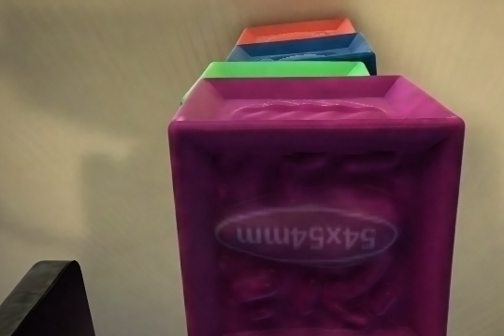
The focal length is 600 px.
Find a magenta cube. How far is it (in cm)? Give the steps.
Location: (305, 280)
Endpoints: (176, 223), (456, 218)
Size in the image = sqrt((456 - 176)^2 + (223 - 218)^2) = 280 px
Physical size ≈ 5.4 cm
Distance from the camera = focal length * physical size / size in the image = 600 * 5.4 / 280 = 11.6 cm
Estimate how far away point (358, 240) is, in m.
0.119
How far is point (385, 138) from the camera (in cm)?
11.2
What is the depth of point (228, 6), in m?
0.307
